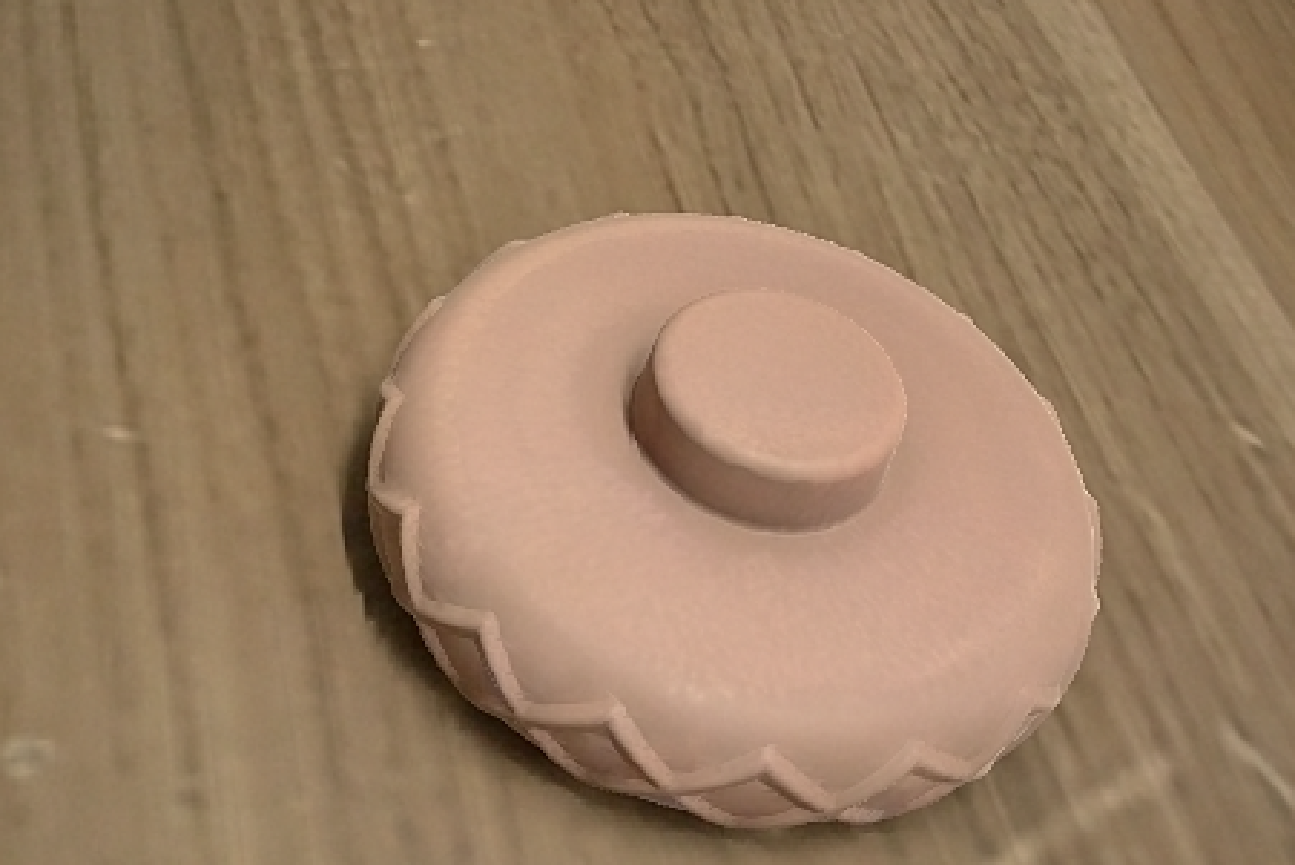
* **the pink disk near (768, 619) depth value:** 16.0 centimetres.
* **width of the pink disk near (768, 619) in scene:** 7.3 centimetres.
